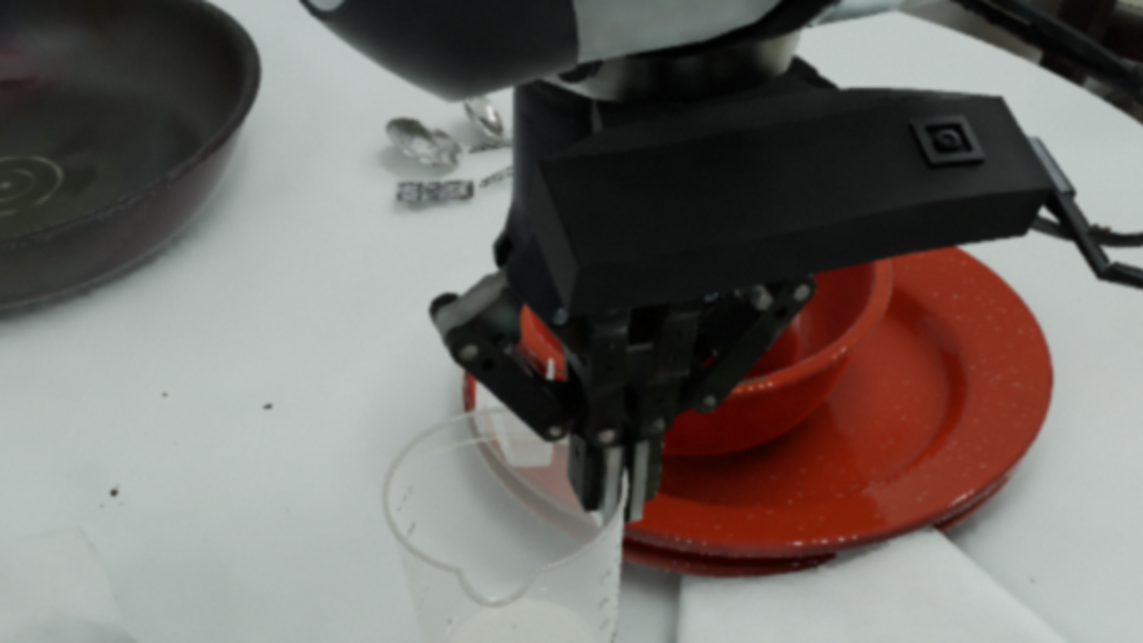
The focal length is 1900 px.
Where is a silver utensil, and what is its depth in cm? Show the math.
Location: (400, 126)
Endpoints: (387, 123), (462, 161)
Size in the image = sqrt((462 - 387)^2 + (161 - 123)^2) = 84 px
True size ≈ 4.7 cm
Distance from the camera = focal length * true size / size in the image = 1900 * 4.7 / 84 = 106.3 cm
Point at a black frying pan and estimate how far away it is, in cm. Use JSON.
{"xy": [21, 105], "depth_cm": 114.9}
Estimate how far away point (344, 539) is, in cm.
81.9
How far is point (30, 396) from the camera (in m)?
0.919
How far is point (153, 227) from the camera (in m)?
0.979
